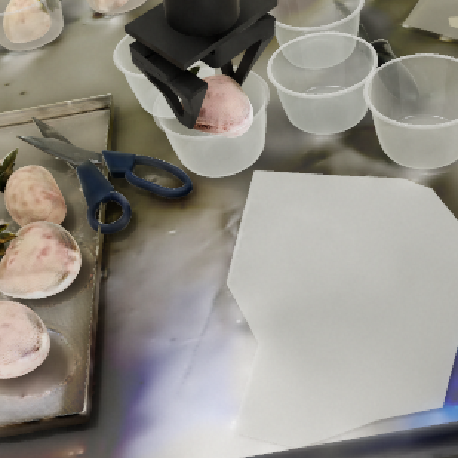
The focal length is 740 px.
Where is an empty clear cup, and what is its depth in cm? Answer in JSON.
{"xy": [307, 89], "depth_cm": 72.3}
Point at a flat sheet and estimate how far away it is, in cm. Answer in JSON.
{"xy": [389, 335], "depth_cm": 50.4}
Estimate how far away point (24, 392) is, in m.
0.51
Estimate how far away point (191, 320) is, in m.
0.54
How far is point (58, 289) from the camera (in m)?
0.56
